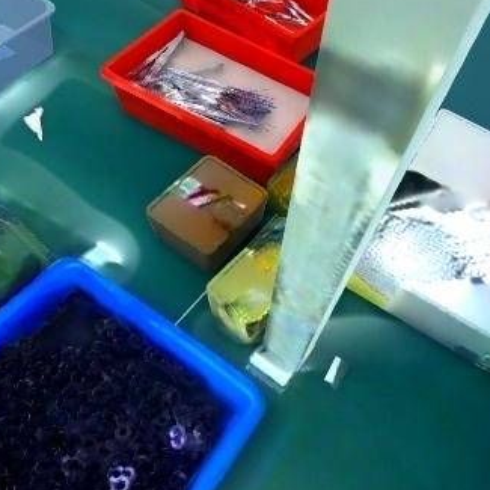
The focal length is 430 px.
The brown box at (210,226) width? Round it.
approx. 0.10 meters

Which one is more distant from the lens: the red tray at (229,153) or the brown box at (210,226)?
the red tray

